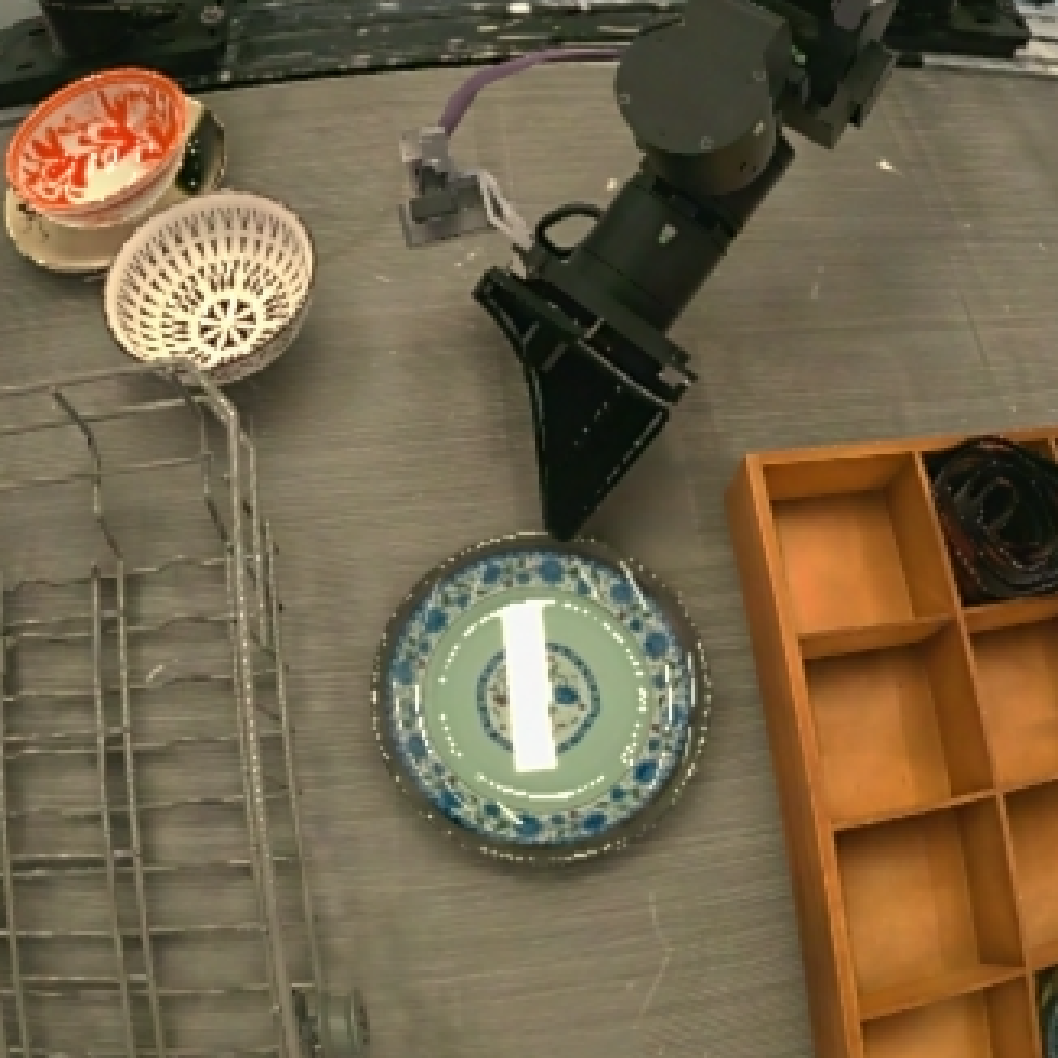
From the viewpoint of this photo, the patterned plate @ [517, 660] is 430 mm away.
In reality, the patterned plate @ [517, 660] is 153 mm wide.
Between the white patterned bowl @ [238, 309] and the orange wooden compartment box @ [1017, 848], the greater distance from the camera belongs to the white patterned bowl.
